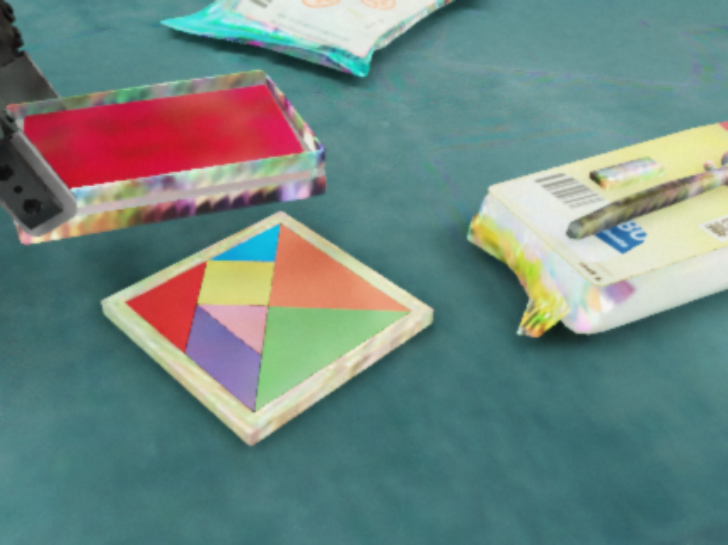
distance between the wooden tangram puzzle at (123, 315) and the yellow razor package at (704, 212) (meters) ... 0.297
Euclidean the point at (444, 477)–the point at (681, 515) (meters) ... 0.094
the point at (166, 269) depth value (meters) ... 0.437
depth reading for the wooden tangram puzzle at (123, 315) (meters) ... 0.408
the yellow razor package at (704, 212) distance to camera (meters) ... 0.432
